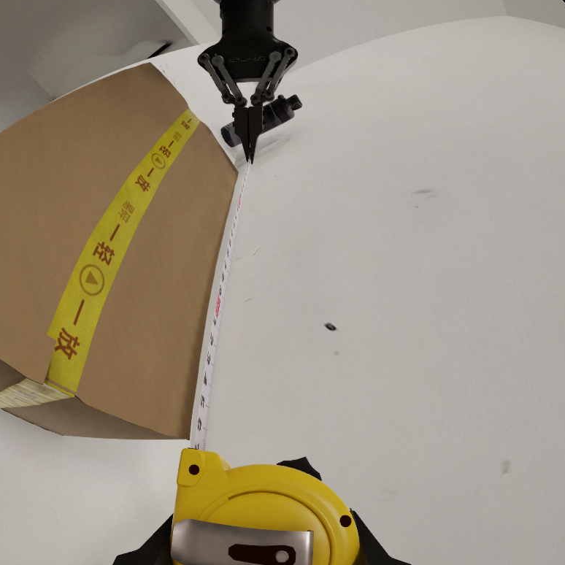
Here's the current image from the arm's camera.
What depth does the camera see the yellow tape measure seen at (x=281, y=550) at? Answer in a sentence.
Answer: The distance from the camera to the yellow tape measure seen at (x=281, y=550) comes out to 5.5 centimeters.
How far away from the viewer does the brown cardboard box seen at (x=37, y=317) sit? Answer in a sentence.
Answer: In this image, the depth of the brown cardboard box seen at (x=37, y=317) is roughly 7.4 centimeters.
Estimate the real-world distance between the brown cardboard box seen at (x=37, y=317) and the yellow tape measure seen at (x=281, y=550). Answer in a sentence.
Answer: Measured in 3D, the distance from the brown cardboard box seen at (x=37, y=317) to the yellow tape measure seen at (x=281, y=550) is 10.7 centimeters.
